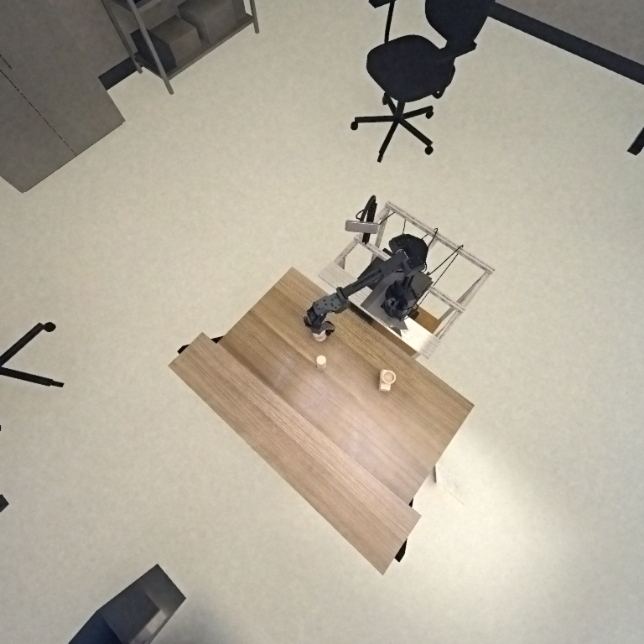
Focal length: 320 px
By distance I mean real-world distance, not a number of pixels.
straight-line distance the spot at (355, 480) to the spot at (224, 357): 0.510 metres
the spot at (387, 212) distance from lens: 1.333 metres
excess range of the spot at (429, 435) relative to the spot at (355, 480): 0.162 metres
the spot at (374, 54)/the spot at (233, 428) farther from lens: The spot at (374, 54)
